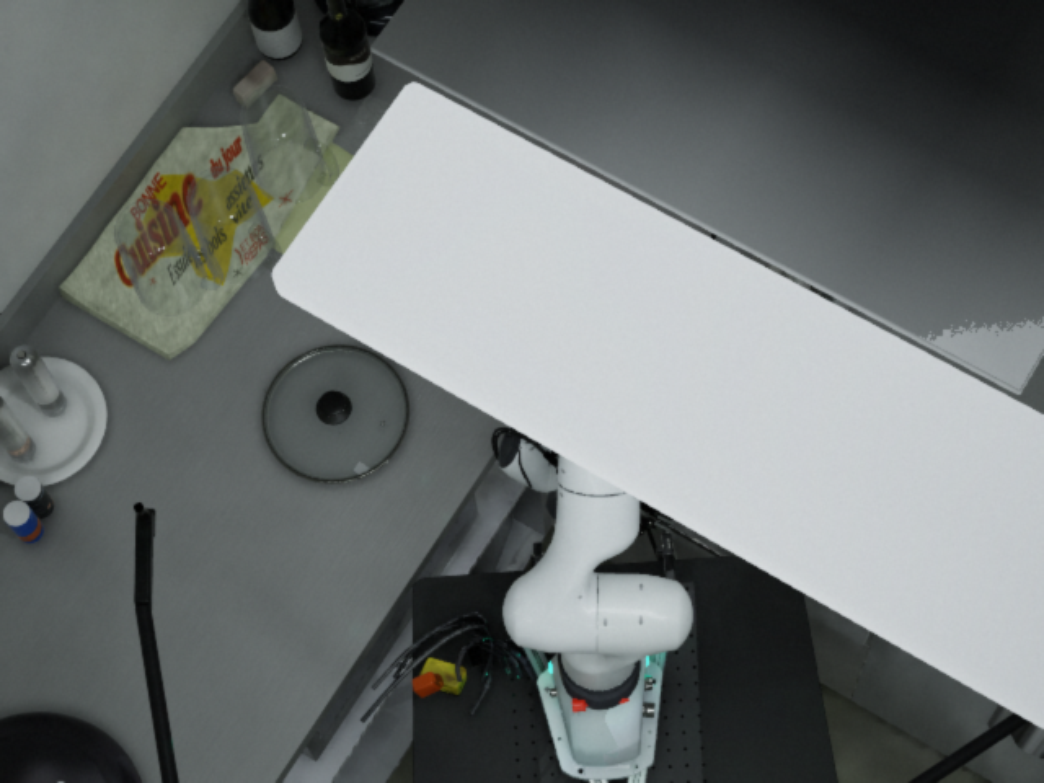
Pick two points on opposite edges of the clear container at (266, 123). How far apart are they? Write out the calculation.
Physical size ~ 12.3 cm
Edge pixels: (251, 162), (313, 126)
Apparent size = sqrt((313 - 251)**2 + (162 - 126)**2) = 72 px
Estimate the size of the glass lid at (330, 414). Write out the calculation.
Physical size ~ 24.1 cm
Edge pixels: (261, 414), (409, 414)
Apparent size = 409 - 261 = 148 px
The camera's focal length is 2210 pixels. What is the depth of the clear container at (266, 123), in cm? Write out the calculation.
Depth = focal length * physical size / apparent size = 2210 * 12.3 / 72 = 377.5 cm
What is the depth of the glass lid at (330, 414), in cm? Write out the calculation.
Depth = focal length * physical size / apparent size = 2210 * 24.1 / 148 = 359.9 cm
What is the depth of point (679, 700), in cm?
332.1
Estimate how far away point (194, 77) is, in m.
3.729
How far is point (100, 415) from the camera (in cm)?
358.8
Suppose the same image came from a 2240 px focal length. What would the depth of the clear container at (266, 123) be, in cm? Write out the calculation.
Depth = focal length * physical size / apparent size = 2240 * 12.3 / 72 = 382.7 cm
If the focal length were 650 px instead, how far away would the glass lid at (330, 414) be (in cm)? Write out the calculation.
Depth = focal length * physical size / apparent size = 650 * 24.1 / 148 = 105.8 cm
